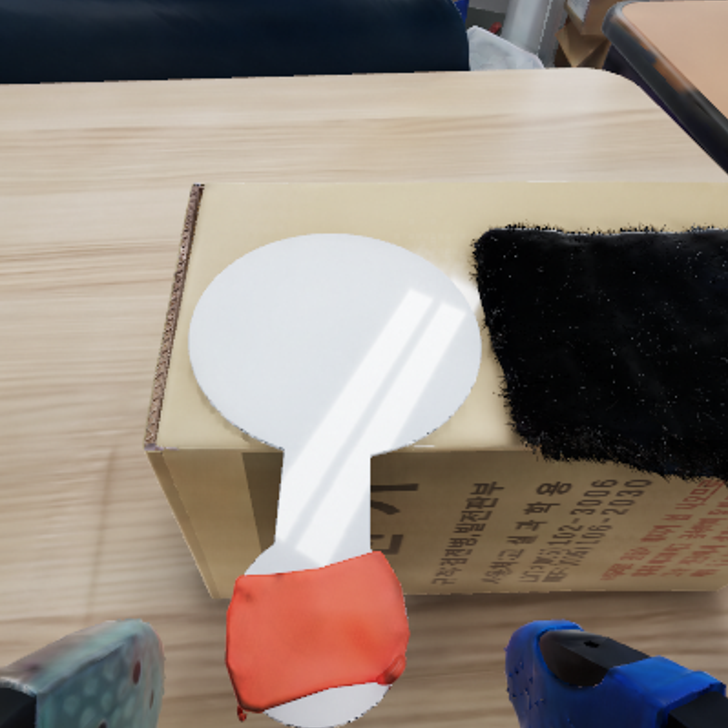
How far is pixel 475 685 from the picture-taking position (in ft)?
0.64

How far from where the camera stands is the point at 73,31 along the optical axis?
461mm

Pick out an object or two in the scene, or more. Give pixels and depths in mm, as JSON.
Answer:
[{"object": "white round paddle", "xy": [367, 369], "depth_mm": 139}, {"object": "black fur cloth", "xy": [570, 353], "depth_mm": 142}]

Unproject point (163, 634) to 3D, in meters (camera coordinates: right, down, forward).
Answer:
(-0.066, 0.088, 0.196)

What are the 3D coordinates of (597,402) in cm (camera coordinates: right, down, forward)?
(5.0, 0.8, 13.3)

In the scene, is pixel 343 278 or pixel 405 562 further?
pixel 405 562

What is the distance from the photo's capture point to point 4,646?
0.19 m

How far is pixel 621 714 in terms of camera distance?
0.07 metres

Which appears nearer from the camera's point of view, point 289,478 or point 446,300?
point 289,478

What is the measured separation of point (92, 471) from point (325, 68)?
1.357 feet

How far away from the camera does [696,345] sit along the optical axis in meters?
0.14

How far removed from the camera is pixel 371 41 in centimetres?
48.7

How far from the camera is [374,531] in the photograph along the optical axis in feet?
0.54

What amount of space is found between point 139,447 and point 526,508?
156 mm

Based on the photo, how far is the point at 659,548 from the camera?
182mm

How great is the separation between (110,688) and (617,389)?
4.41 inches

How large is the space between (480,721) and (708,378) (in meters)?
0.12

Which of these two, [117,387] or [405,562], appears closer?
[405,562]
